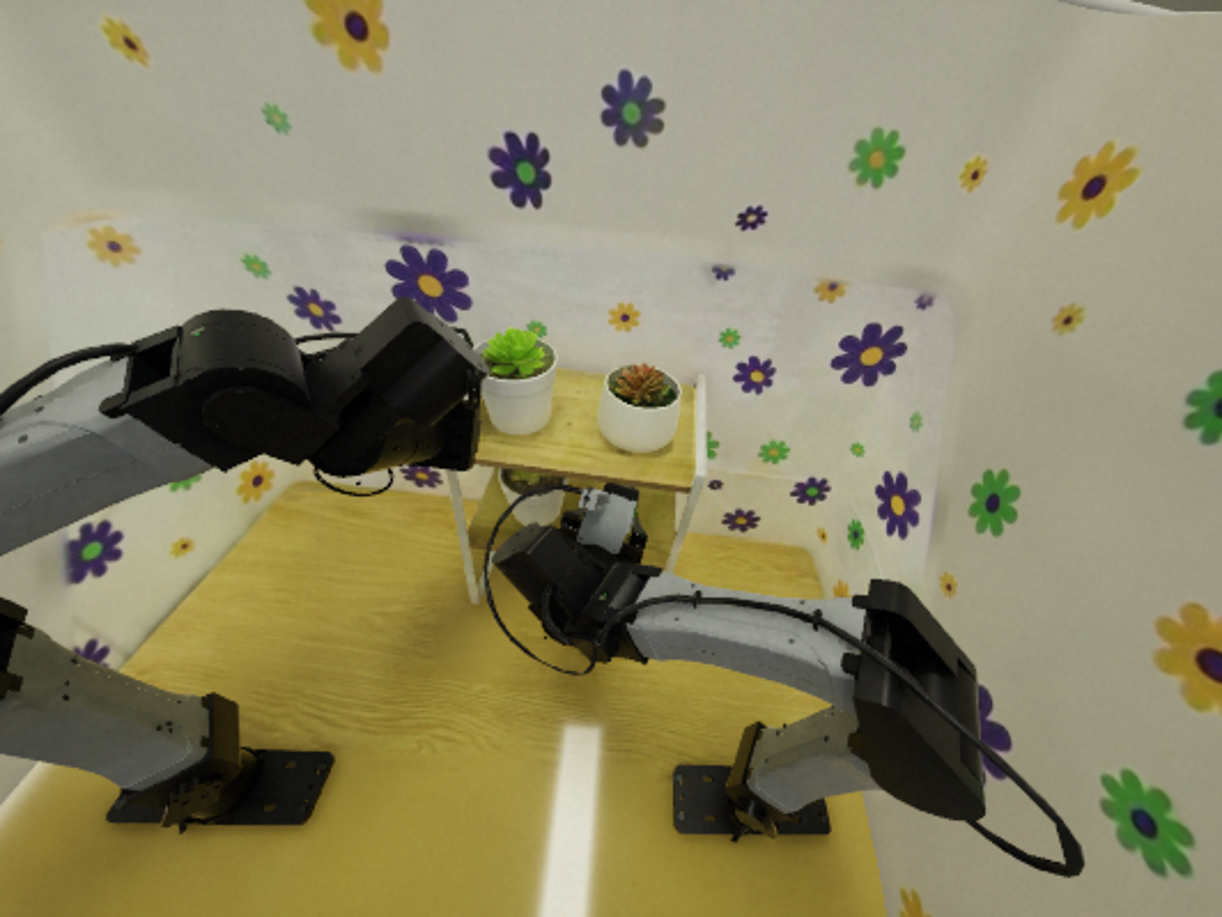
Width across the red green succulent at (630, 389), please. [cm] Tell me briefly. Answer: Looks like 9.3 centimetres.
